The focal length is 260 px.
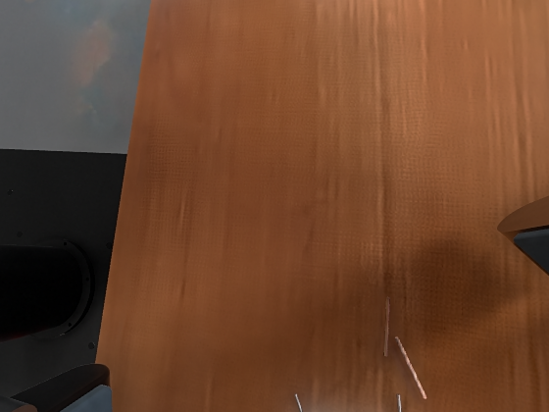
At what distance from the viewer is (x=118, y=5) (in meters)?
1.080

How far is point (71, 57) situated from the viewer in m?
1.042

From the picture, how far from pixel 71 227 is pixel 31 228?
0.096 meters

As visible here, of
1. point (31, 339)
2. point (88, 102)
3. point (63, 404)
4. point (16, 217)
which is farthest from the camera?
point (88, 102)

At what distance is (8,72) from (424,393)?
172.6cm

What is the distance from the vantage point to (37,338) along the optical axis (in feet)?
1.402

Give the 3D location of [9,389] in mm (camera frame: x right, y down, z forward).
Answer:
(-516, 357, 409)

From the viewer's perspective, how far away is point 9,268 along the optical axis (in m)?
0.316

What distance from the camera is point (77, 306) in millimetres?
427

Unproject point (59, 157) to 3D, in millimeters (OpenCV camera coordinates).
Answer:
(-472, -103, 504)

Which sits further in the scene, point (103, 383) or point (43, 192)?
point (43, 192)

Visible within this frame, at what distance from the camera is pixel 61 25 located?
3.540 ft

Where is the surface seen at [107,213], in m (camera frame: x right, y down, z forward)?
(-0.340, 0.017, 0.474)

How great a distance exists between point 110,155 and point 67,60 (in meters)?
0.943

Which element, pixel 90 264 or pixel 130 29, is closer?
pixel 90 264

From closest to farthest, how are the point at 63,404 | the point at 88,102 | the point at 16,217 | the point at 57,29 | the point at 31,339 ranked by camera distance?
the point at 63,404 < the point at 31,339 < the point at 16,217 < the point at 88,102 < the point at 57,29

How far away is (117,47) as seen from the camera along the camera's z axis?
1.037 metres

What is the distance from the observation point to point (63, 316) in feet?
1.324

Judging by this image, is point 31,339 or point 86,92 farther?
point 86,92

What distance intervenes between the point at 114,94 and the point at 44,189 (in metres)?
0.670

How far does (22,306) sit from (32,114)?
109.9cm

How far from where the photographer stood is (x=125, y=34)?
3.435 feet

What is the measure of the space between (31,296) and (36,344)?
186mm
